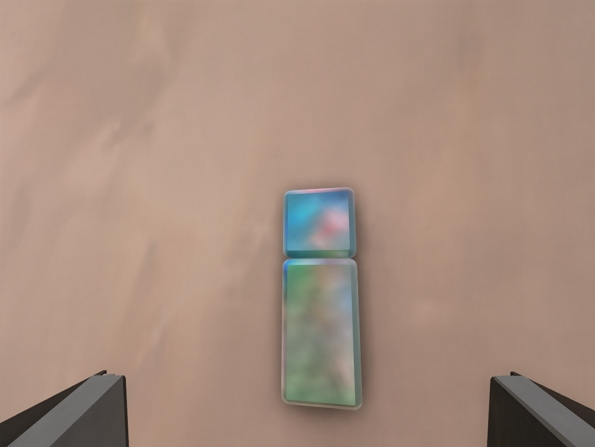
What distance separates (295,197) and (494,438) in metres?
0.088

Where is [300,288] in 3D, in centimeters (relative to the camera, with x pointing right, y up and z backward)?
(0.1, -2.5, -10.3)

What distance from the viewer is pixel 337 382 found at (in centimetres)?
9.4

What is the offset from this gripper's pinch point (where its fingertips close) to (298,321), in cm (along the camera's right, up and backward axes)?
(-0.2, 0.7, -3.7)

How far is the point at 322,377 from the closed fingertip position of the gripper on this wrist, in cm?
3.4

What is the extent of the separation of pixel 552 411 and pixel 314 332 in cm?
6.6

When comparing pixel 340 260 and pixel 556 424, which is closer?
pixel 556 424

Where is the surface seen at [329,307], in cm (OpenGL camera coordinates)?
(1.2, -3.1, -10.0)

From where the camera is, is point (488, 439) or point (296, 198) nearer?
point (488, 439)

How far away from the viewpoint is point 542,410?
4.4 centimetres

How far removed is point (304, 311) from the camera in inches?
3.98

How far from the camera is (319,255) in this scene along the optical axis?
0.347 feet

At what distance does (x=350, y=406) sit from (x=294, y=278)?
0.048m

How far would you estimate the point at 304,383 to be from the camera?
0.316 ft

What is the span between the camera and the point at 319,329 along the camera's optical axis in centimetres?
9.9

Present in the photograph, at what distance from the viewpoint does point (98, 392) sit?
49mm

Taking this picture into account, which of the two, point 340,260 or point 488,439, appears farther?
point 340,260

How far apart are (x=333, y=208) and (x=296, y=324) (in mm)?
46

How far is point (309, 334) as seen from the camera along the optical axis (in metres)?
0.099

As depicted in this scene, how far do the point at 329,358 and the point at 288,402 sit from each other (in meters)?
0.022

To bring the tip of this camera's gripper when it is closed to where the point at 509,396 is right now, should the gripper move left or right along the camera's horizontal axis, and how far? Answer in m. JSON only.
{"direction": "right", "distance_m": 0.037}

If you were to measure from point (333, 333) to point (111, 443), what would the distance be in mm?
67

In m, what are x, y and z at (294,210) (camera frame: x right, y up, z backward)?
(-0.001, 0.005, -0.109)

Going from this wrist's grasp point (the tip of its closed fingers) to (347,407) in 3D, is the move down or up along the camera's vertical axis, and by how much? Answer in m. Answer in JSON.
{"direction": "down", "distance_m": 0.021}

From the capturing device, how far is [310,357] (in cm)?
9.8
